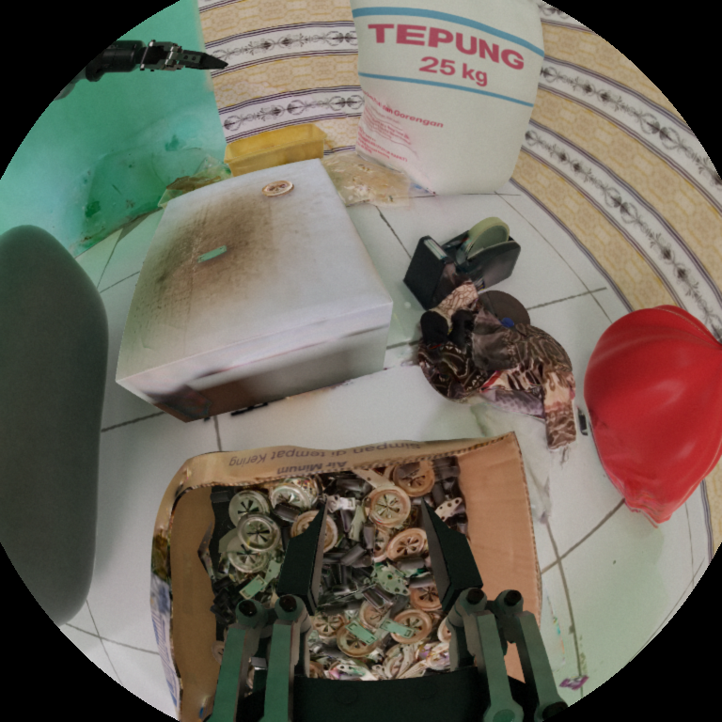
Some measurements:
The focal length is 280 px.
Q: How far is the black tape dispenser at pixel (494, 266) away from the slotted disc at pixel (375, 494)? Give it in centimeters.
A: The black tape dispenser at pixel (494, 266) and the slotted disc at pixel (375, 494) are 30.4 cm apart.
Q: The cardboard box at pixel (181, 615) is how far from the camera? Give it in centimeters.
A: In this image, the depth of the cardboard box at pixel (181, 615) is roughly 12.8 cm.
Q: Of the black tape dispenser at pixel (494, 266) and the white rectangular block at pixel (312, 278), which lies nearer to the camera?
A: Measured from the camera, the closer of the black tape dispenser at pixel (494, 266) and the white rectangular block at pixel (312, 278) is the white rectangular block.
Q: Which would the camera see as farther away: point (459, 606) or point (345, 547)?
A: In this photo, of point (459, 606) and point (345, 547), the more distant one is point (345, 547).
